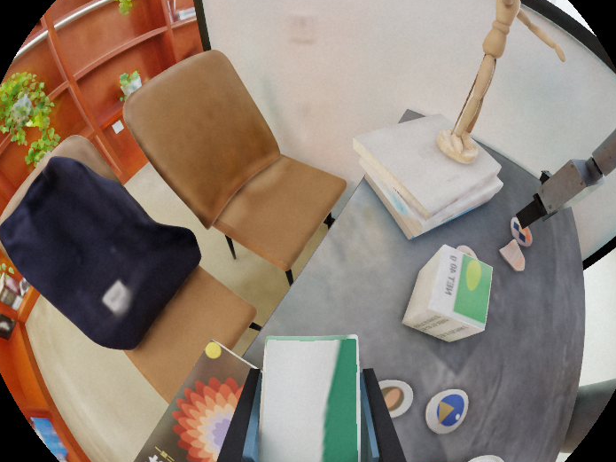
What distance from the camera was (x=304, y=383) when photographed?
0.216 ft

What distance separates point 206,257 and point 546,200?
1283mm

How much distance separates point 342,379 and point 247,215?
740mm

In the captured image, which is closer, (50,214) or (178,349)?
(50,214)

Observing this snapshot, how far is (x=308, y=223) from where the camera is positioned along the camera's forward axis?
74.8cm

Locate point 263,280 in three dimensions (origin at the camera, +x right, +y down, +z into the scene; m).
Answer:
(-0.208, 0.232, 1.080)

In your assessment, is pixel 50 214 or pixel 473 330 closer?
pixel 473 330

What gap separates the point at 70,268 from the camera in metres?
0.34

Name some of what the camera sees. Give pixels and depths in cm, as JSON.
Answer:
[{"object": "beige wooden mannequin", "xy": [463, 149], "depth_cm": 30.5}, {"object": "navy rucksack", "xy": [72, 253], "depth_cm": 34.7}, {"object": "chair", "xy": [214, 144], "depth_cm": 66.6}]

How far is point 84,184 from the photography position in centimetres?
33.6

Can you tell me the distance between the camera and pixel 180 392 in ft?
0.60

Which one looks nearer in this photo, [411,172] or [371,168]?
[411,172]

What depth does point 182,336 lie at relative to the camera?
55.1 centimetres

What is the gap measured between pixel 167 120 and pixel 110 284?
43.5cm

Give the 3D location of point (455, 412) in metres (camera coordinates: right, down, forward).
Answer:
(0.183, 0.229, 0.193)

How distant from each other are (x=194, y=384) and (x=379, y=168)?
0.35 meters

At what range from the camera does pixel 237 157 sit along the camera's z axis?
2.510 feet

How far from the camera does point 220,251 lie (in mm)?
1162
